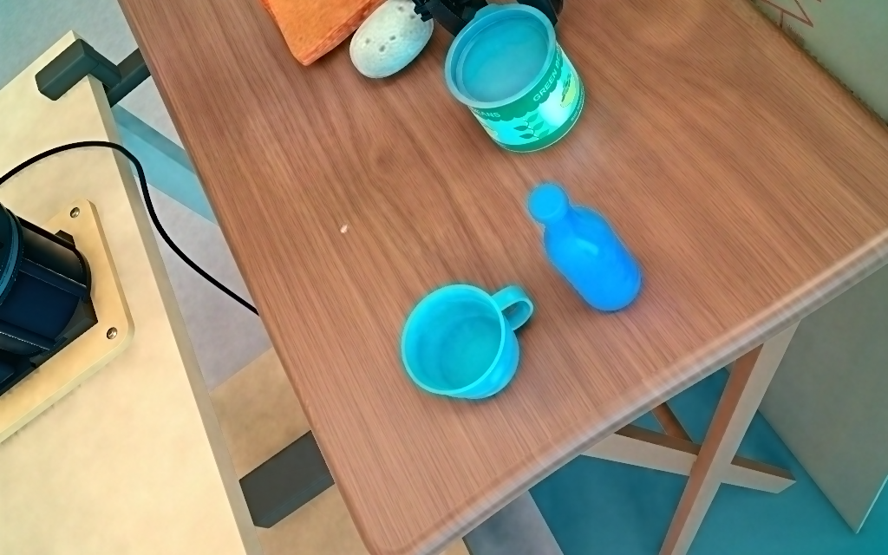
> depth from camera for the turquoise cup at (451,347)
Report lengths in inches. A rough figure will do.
20 inches
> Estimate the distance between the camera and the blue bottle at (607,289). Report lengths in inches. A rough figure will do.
17 inches
